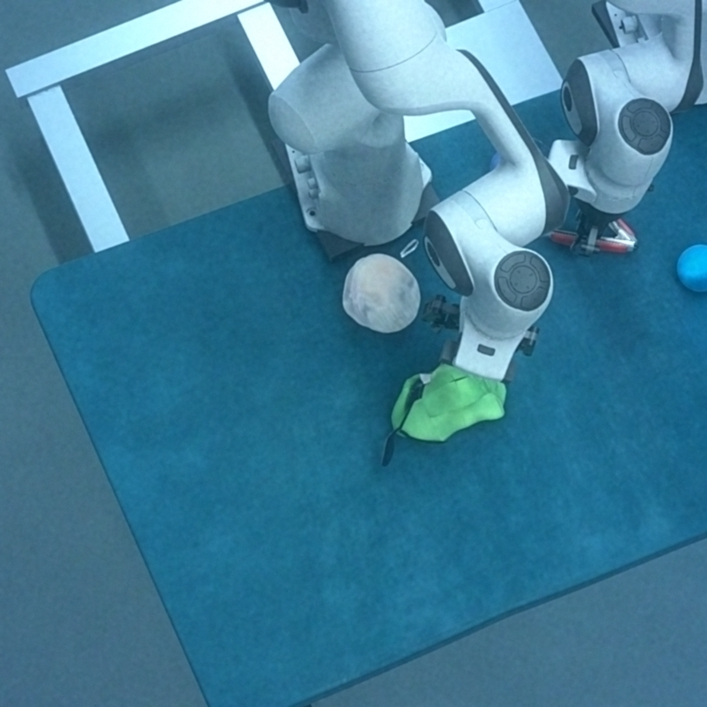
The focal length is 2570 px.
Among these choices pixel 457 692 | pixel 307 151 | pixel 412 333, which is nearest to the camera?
pixel 307 151

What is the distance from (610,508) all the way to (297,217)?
0.60 metres

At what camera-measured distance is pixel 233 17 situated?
4342 millimetres

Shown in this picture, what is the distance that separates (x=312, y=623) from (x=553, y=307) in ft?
1.80

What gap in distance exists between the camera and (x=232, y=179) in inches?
173.14

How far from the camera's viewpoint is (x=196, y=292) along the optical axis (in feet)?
11.50

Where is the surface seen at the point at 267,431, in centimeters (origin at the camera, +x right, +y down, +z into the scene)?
(-11.5, 10.4, 341.4)

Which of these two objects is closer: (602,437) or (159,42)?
(602,437)

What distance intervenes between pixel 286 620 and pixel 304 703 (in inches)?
4.37

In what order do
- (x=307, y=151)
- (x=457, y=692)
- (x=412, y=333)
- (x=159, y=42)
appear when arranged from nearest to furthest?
(x=307, y=151) → (x=412, y=333) → (x=457, y=692) → (x=159, y=42)

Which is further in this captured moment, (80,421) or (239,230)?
(80,421)

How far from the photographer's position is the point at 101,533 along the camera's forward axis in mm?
4137

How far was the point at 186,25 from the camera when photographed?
4.32 meters

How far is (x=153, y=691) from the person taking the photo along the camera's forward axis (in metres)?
4.02

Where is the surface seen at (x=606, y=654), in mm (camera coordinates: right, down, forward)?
(395, 470, 4011)

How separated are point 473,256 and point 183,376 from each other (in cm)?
61.0

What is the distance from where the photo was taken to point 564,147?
330.4cm

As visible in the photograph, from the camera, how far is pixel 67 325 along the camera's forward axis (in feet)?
11.46

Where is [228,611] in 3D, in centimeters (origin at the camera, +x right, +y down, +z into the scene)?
(-16.1, 33.3, 331.0)

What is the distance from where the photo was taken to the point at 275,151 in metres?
3.57

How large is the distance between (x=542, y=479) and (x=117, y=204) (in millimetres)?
1282

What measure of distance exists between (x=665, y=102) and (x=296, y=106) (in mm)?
471

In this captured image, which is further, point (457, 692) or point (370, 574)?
point (457, 692)
